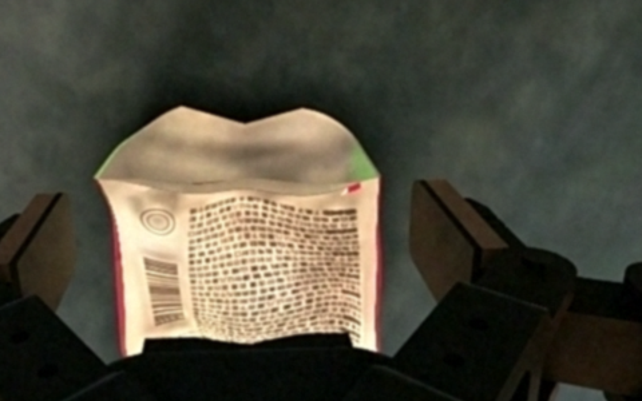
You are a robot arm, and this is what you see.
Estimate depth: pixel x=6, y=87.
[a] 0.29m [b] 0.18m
b
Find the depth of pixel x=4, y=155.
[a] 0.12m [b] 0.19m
b
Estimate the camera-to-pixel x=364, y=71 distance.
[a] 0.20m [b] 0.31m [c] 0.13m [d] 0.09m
a
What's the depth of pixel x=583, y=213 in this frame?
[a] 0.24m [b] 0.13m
a
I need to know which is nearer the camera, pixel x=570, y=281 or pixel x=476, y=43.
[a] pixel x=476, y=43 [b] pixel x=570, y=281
b
